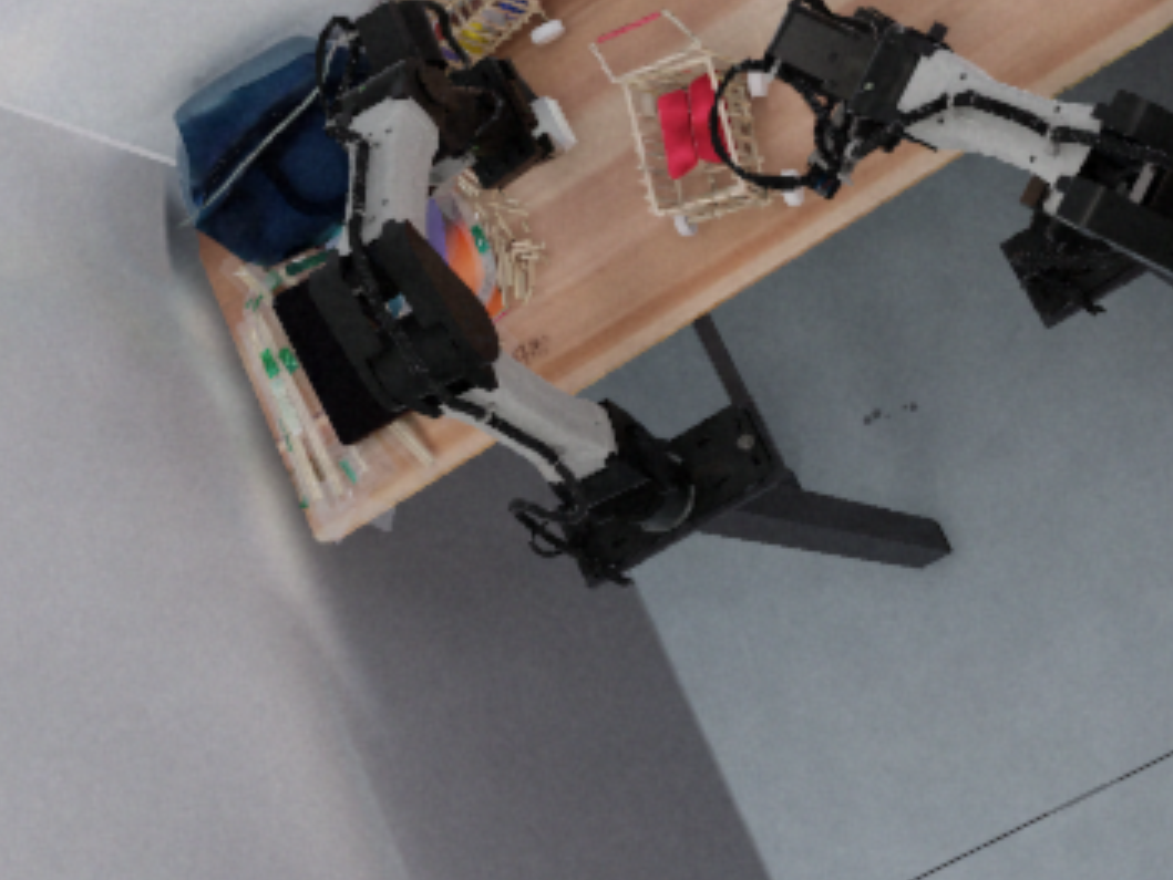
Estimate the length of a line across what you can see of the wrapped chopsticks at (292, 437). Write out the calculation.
Physical span ~ 21.3 cm
Edges: (245, 319), (323, 514)
Span in pixels = sqrt((323 - 245)**2 + (514 - 319)**2) = 210 px
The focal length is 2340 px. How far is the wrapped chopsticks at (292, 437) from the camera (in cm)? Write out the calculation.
Depth = focal length * physical span / span in pixels = 2340 * 21.3 / 210 = 237.3 cm
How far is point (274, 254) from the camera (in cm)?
224.7
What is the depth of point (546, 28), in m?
2.144
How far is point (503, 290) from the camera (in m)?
2.151
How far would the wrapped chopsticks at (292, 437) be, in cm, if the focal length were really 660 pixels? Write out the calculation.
Depth = focal length * physical span / span in pixels = 660 * 21.3 / 210 = 66.9 cm
